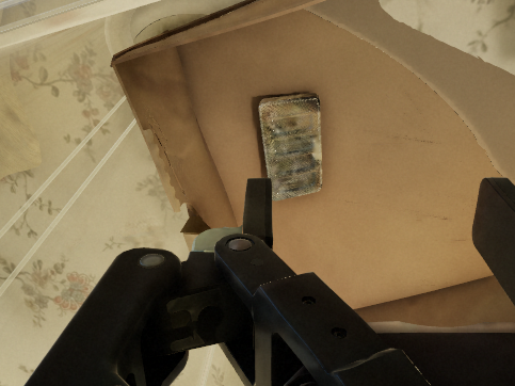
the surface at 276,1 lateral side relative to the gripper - left
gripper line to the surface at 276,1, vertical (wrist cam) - 36 millimetres up
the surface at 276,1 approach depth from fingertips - 205 millimetres
